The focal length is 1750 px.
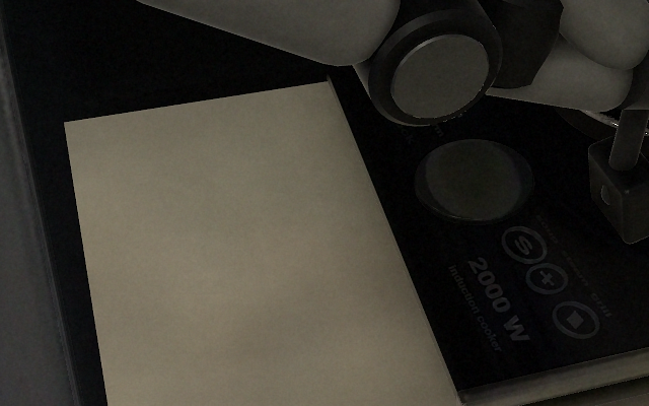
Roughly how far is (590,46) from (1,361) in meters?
0.84

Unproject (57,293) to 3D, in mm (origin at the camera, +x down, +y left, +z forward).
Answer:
(78, 229, 1497)

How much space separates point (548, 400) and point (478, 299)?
0.07m

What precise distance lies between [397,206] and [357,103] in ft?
0.32

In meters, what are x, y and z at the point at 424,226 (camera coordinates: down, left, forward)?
(0.014, -0.059, 1.031)

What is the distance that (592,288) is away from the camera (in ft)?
3.25

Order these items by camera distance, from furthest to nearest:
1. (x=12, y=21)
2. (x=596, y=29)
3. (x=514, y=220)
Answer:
(x=12, y=21), (x=514, y=220), (x=596, y=29)

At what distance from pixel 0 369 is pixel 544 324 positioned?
69.2 cm

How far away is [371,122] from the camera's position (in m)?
1.10

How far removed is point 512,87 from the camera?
0.83m

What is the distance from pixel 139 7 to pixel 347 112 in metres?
0.26

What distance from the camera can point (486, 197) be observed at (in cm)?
104.2

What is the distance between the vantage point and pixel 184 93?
4.472 feet

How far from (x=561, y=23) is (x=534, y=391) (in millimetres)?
219

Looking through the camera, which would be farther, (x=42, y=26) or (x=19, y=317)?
(x=19, y=317)

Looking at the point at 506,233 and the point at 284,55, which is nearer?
the point at 506,233

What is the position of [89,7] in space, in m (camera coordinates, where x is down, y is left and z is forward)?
(-0.144, 0.173, 1.289)

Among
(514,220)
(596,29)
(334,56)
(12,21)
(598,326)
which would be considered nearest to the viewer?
(334,56)

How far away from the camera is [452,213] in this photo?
1032mm

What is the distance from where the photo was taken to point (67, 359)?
5.115ft

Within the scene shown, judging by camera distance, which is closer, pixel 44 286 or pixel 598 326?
pixel 598 326

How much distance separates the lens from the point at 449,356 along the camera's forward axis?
958 mm

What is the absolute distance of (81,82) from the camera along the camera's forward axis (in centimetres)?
133.4
